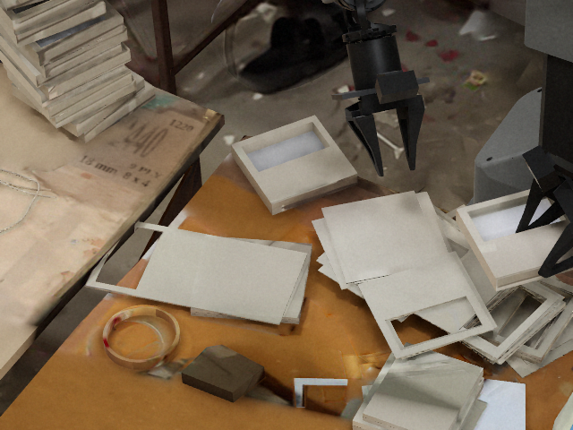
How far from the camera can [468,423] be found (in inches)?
99.42

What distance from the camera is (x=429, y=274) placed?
2.632 meters

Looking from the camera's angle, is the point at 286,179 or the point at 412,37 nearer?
the point at 286,179

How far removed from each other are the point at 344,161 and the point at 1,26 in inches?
17.93

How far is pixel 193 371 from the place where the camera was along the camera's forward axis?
2574mm

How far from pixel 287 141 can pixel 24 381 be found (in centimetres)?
104.2

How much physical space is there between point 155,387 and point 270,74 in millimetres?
1681

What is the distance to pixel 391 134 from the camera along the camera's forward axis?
412.1cm

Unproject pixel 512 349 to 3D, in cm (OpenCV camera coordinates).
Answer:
(25.6, 15.3, 255.9)

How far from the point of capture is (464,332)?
2.560m

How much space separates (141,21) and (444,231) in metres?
1.781

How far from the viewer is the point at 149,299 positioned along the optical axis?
2.666 m

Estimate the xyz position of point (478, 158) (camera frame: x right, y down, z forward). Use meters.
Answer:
(0.301, -0.089, 3.549)

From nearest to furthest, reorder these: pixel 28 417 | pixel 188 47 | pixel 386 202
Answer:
pixel 28 417, pixel 386 202, pixel 188 47

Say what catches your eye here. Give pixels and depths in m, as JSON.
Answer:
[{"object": "flat board", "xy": [235, 280], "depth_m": 2.680}, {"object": "dark flat block", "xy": [241, 373], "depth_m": 2.570}]

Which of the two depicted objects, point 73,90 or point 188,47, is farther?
point 188,47

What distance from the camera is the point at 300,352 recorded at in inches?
102.90

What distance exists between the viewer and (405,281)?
8.619 feet
